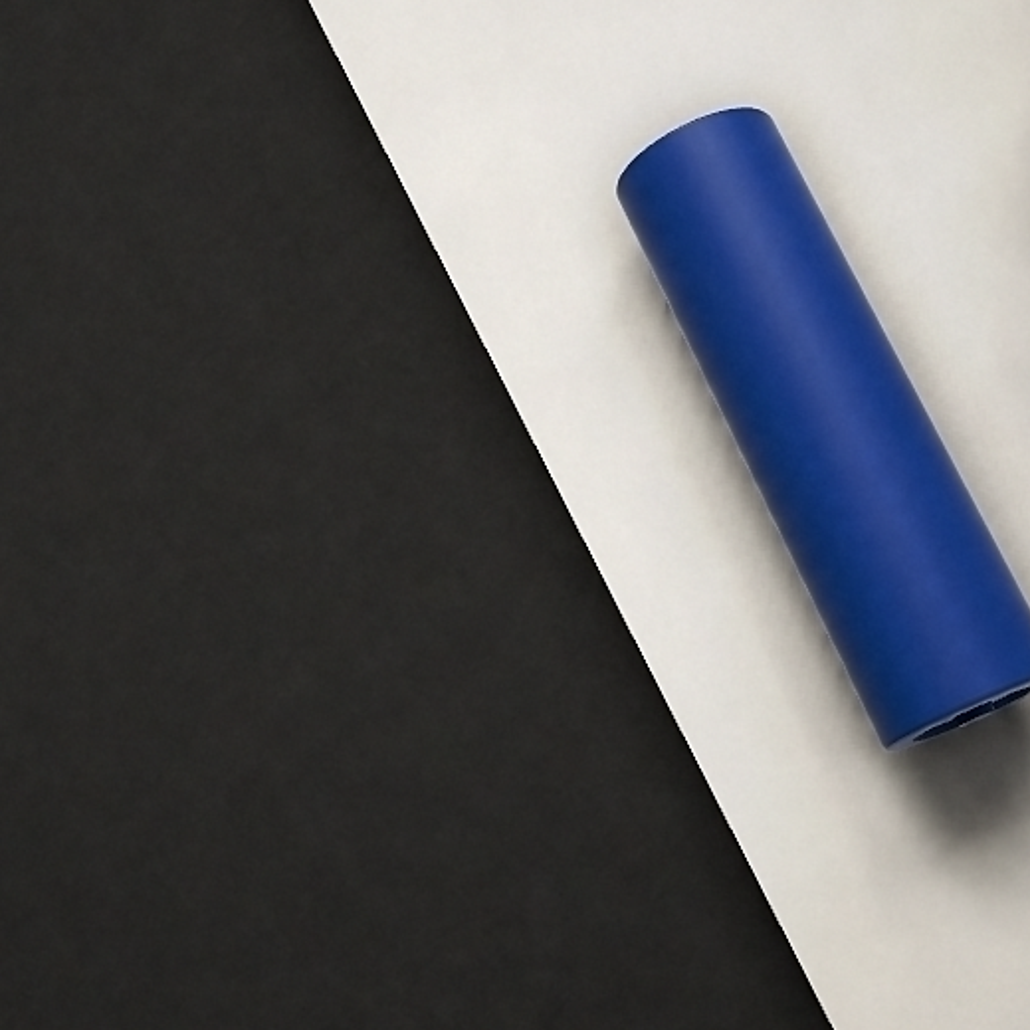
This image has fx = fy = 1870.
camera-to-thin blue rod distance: 13.5 cm
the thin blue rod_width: 1.4 cm
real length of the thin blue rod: 5.0 cm
